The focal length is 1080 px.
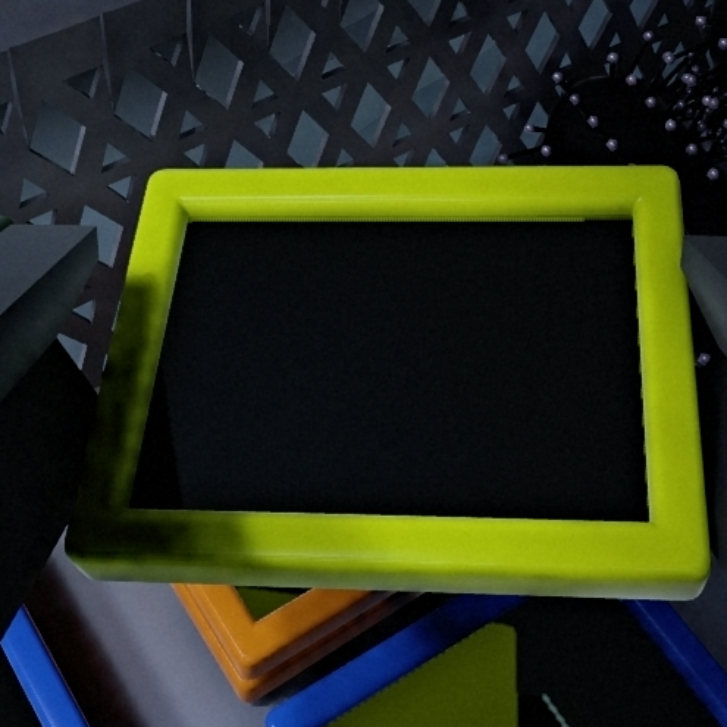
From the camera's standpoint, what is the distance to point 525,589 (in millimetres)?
87

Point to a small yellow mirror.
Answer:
[476,431]

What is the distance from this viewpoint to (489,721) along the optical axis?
133 millimetres

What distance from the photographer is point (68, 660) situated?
5.84 inches

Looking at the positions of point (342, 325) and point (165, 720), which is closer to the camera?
point (342, 325)

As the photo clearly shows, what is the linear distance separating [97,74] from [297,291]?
0.185 feet

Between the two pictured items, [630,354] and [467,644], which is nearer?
[630,354]

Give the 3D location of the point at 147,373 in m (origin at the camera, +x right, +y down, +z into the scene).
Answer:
(-0.019, 0.001, 0.098)

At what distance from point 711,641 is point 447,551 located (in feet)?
0.27

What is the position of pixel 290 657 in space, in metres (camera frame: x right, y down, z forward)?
(-0.009, 0.038, 0.141)

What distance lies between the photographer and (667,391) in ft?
0.29

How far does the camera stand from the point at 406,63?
0.554 ft

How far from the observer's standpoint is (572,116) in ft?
0.60

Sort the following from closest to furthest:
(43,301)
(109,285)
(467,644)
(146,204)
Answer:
(43,301)
(146,204)
(467,644)
(109,285)

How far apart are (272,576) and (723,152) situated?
115 millimetres

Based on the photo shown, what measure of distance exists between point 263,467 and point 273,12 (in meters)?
0.08

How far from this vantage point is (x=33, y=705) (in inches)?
5.22

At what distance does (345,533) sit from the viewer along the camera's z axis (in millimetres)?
87
